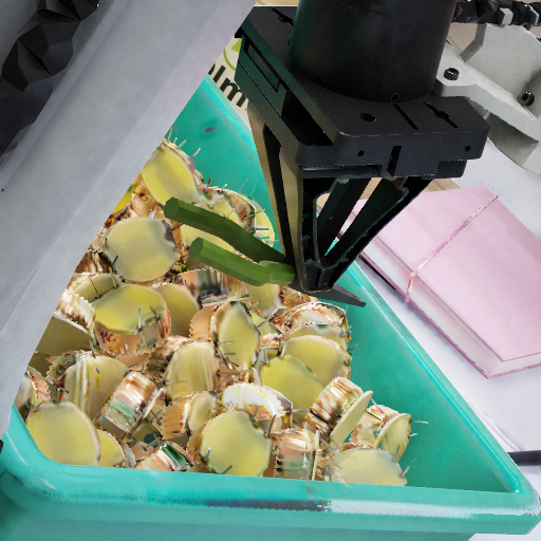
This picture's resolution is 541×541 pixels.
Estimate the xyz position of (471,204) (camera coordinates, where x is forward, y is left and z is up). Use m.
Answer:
(1.167, -0.142, 0.047)

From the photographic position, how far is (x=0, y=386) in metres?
0.339

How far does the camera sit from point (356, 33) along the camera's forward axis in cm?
59.2

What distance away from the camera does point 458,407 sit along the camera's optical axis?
0.749 metres

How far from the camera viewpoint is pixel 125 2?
298mm

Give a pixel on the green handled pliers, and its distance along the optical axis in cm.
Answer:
[225,228], 66.6 cm

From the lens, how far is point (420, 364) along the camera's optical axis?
0.766m

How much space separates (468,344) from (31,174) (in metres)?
0.714

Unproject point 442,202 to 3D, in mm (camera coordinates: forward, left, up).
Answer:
(1133, -118, 47)

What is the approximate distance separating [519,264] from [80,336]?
1.791 feet

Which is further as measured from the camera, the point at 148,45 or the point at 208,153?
the point at 208,153

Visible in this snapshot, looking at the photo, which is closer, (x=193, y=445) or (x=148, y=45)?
(x=148, y=45)

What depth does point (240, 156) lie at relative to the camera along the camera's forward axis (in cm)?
86.8

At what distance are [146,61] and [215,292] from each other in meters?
0.398

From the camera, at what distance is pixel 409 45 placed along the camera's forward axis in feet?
1.954

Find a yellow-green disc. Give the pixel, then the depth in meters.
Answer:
(222, 327), 0.675 meters

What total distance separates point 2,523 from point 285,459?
0.130 metres

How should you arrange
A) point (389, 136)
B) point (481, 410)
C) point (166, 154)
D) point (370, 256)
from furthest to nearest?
point (370, 256) > point (481, 410) > point (166, 154) > point (389, 136)

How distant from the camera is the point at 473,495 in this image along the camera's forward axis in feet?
2.251
